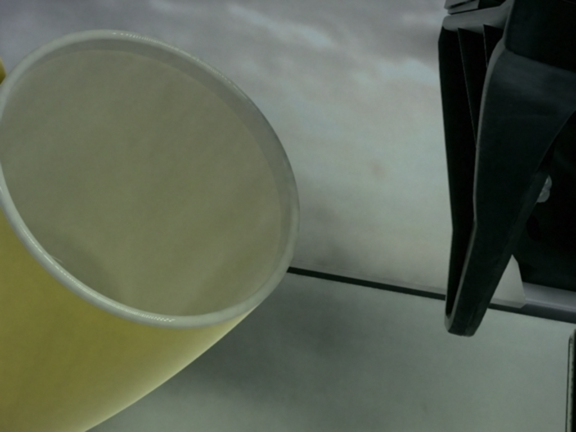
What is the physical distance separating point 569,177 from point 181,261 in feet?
0.690

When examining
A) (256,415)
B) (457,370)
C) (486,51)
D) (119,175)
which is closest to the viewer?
(486,51)

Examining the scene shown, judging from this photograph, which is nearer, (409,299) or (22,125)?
(22,125)

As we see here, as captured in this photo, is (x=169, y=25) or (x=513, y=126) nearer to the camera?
(x=513, y=126)

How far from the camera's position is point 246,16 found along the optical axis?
1.780 feet

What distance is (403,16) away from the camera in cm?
58.5

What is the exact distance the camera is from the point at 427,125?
562 millimetres

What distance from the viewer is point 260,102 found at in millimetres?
526

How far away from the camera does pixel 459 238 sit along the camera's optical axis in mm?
399

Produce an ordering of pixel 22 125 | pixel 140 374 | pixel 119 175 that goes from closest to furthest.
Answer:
1. pixel 140 374
2. pixel 22 125
3. pixel 119 175

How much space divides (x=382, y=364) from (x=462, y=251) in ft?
0.366

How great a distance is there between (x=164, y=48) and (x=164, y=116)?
2.6 centimetres

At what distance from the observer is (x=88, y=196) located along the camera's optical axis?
1.427 ft

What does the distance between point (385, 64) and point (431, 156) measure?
0.040 metres

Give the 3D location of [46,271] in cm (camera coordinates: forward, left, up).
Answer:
(33.8, 5.4, -1.2)

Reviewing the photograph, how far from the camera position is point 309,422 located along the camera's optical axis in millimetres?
477

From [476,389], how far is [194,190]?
0.495 feet

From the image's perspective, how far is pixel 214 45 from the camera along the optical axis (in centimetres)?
52.8

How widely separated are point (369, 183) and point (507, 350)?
76mm

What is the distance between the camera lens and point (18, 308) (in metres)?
0.351

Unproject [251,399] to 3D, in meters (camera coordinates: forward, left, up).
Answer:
(0.470, 0.011, -0.057)

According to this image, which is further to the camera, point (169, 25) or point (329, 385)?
point (169, 25)

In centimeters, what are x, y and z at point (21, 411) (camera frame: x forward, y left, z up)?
(38.9, 6.8, -5.0)
